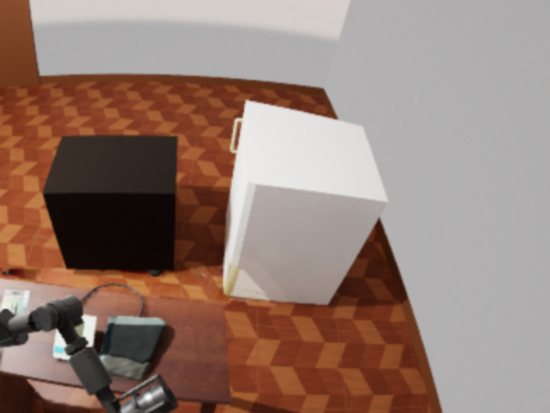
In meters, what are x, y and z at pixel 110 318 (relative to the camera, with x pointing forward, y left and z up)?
(1.079, 0.479, -0.319)

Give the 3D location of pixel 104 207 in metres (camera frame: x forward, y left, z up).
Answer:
(1.697, 0.756, 0.008)

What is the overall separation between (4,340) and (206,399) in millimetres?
558

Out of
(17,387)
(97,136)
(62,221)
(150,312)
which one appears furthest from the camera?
(97,136)

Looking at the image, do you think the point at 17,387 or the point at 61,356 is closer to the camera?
the point at 61,356

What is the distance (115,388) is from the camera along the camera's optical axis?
38.00 inches

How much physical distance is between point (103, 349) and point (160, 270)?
1.092 metres

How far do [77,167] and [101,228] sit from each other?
1.013 feet

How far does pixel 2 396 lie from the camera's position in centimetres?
119.6

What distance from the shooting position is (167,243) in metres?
1.947

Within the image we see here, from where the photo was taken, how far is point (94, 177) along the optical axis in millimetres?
1688

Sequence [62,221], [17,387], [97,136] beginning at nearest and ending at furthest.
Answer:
[17,387] < [62,221] < [97,136]

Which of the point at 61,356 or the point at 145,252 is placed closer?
the point at 61,356

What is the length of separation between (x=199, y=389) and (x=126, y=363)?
8.58 inches

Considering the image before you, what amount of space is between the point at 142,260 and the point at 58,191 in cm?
60.7

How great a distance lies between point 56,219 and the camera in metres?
1.696

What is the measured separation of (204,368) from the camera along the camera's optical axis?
1.067m

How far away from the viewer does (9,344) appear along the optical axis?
2.576 feet

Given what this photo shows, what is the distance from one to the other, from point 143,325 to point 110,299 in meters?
0.154

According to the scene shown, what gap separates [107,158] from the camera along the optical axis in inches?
70.55

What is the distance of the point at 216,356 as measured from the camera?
1103mm

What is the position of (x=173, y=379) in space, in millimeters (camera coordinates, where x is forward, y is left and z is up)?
(1023, 279, -477)
